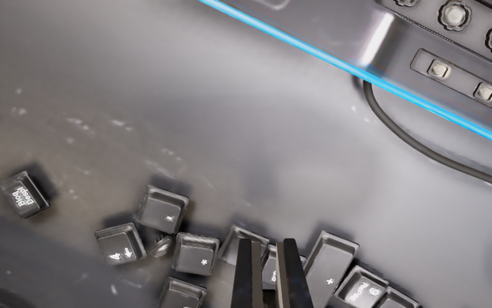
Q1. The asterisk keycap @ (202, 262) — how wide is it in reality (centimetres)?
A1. 2 centimeters

